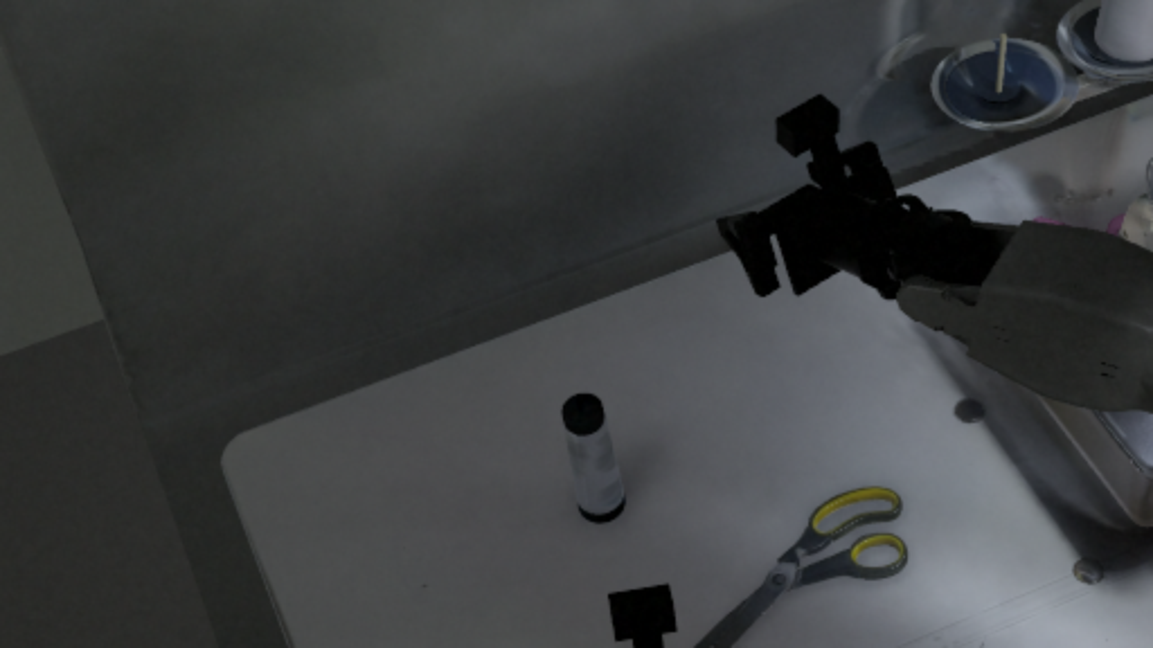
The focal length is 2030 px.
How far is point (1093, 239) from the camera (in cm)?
139.9
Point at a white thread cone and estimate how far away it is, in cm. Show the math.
Pixel: (604, 507)
Opposite edges: (570, 463), (614, 453)
Size in pixels = √((614 − 570)² + (463 − 453)²) = 45 px
True size ≈ 3.9 cm
Distance from the camera = focal length × true size ÷ size in pixels = 2030 × 3.9 ÷ 45 = 175.9 cm
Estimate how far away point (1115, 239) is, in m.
1.398
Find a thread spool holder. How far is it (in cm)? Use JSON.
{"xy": [996, 70], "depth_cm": 195.9}
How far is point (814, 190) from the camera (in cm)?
153.7
